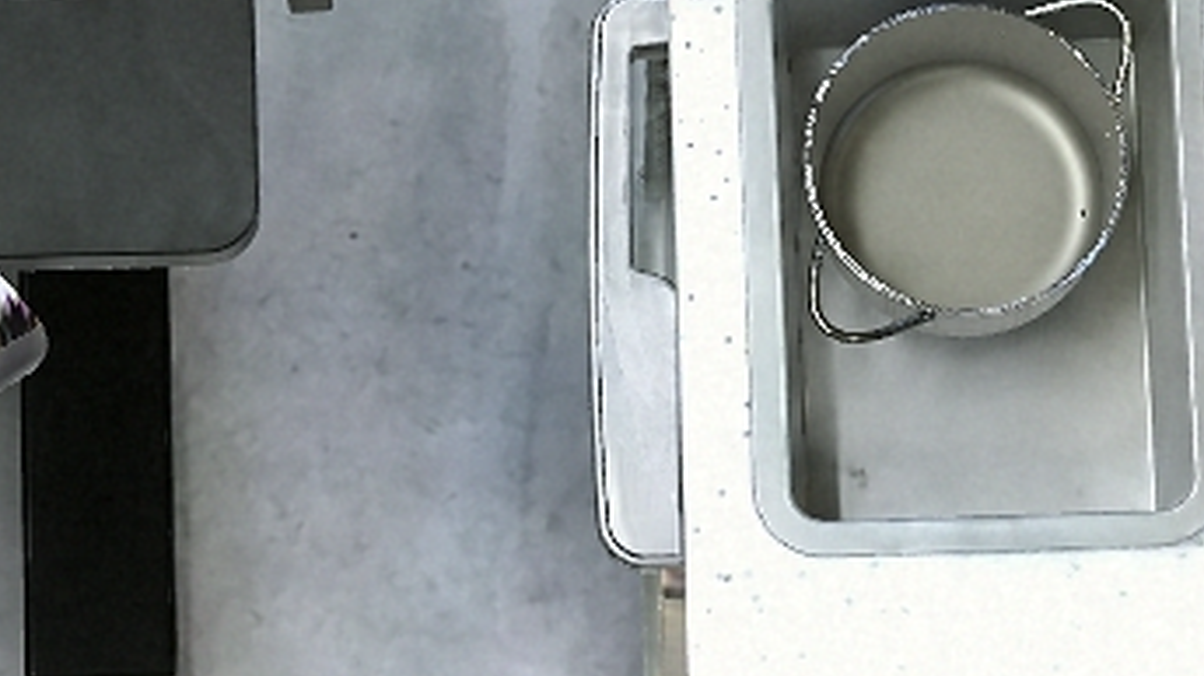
**Question:** teleop here, will the silver pot fit between the pads at 0.06 m open?
**Answer:** No.

